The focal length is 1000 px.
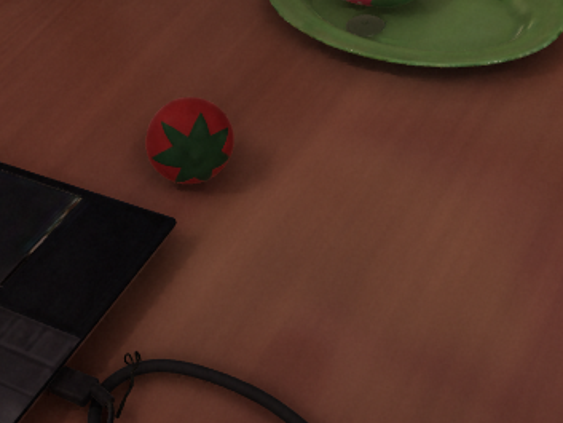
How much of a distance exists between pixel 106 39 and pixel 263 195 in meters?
0.217

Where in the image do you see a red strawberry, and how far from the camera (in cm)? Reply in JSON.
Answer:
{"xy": [184, 138], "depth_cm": 57.4}

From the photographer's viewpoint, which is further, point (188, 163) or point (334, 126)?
point (334, 126)

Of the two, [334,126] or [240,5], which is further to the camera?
[240,5]

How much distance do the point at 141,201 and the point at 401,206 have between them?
15.5 cm

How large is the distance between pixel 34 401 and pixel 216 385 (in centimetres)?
8.8

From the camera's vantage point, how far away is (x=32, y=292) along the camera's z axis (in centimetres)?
52.9

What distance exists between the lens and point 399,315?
52.3 cm

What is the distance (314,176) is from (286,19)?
0.492ft

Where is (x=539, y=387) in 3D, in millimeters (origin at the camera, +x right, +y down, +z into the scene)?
(123, 83, 485)

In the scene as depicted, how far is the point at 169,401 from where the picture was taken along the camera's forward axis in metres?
0.495

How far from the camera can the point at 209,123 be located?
1.900ft

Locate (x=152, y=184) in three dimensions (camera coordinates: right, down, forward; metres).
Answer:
(-0.079, -0.017, 0.612)

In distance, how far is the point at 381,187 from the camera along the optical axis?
0.593 metres

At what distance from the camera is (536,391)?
48.3cm

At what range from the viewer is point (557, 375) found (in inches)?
19.25

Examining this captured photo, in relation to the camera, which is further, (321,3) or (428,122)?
(321,3)

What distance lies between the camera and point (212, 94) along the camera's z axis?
672 mm
